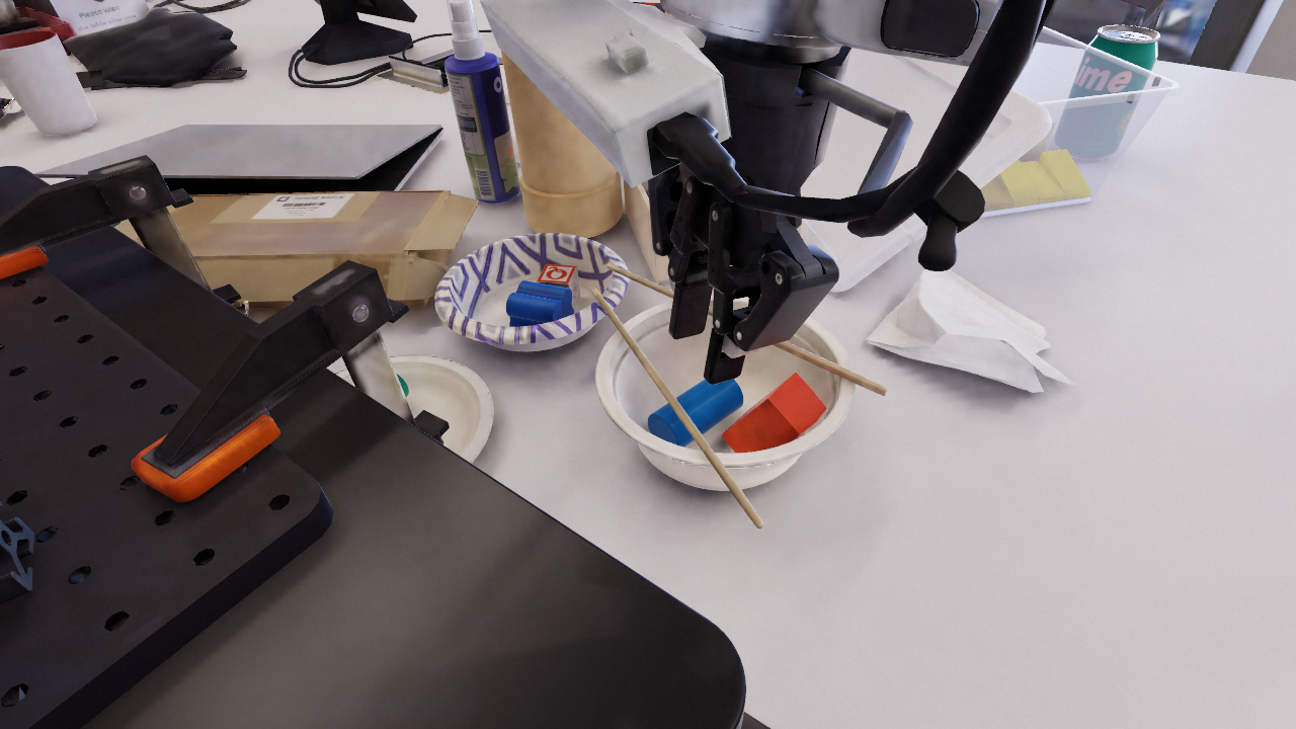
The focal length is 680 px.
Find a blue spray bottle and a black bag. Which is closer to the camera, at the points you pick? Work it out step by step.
Blue spray bottle: pixel (479, 126), depth: about 65.5 cm
Black bag: pixel (178, 55), depth: about 106.4 cm
Comparison: 65.5 < 106.4
Closer: blue spray bottle
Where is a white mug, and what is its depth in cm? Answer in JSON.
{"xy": [57, 87], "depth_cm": 87.9}
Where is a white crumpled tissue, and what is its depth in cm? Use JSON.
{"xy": [963, 314], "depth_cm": 48.5}
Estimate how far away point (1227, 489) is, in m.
0.40
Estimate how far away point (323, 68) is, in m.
1.09
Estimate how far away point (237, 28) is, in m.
1.30
